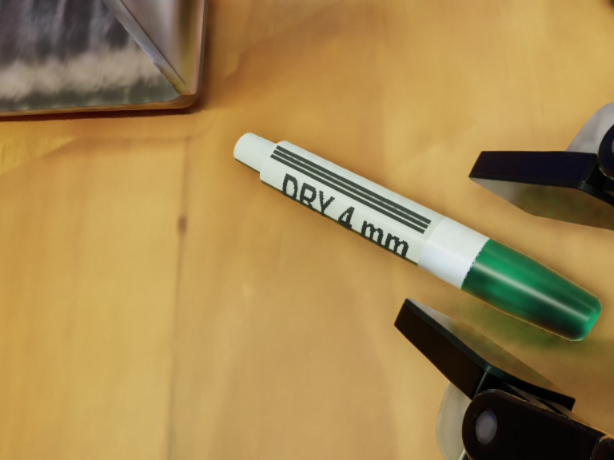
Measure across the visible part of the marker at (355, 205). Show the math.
True size ≈ 1.7 cm
Edges: (344, 228), (368, 179)
Size in the image = √((368 - 344)² + (228 - 179)²) = 55 px
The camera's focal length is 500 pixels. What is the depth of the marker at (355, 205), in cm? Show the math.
Distance from the camera = focal length × true size / size in the image = 500 × 1.7 / 55 = 15.5 cm
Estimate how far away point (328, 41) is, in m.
0.188
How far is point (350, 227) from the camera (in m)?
0.153
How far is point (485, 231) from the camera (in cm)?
15.7
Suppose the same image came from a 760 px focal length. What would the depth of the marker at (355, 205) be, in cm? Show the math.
Distance from the camera = focal length × true size / size in the image = 760 × 1.7 / 55 = 23.5 cm
